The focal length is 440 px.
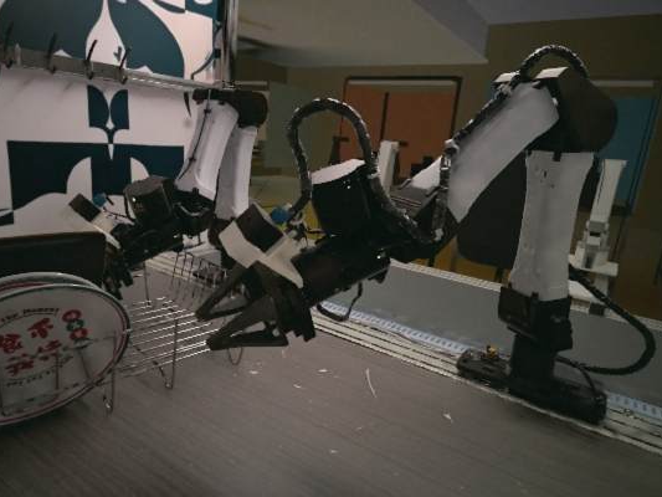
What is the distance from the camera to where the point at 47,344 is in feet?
1.570

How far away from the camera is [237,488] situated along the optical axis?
441 millimetres

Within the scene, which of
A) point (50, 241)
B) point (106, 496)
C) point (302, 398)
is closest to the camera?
point (106, 496)

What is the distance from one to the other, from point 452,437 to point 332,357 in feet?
0.766

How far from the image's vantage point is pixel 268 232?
38.5cm

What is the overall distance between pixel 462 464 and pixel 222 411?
0.966 ft

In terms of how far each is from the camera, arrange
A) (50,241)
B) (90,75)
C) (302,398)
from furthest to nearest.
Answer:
(90,75), (302,398), (50,241)

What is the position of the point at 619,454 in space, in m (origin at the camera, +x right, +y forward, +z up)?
(0.357, 0.564, -0.255)

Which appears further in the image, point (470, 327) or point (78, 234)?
point (470, 327)

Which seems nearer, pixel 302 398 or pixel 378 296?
pixel 302 398

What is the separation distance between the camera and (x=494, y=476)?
1.641 feet

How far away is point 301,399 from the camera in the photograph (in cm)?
60.2

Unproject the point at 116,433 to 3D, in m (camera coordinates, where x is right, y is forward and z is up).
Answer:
(-0.248, 0.499, -0.213)

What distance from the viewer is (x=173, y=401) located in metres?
0.566

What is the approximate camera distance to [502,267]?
2.182 m

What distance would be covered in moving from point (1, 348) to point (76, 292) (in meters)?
0.094

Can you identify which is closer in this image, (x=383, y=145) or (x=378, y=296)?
(x=378, y=296)

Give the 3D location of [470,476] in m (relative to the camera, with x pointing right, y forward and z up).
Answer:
(0.153, 0.496, -0.252)

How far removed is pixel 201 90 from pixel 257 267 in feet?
1.687

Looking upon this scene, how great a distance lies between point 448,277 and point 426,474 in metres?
0.800

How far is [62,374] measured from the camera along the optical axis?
516mm

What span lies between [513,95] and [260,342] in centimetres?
40.2

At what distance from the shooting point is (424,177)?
517mm
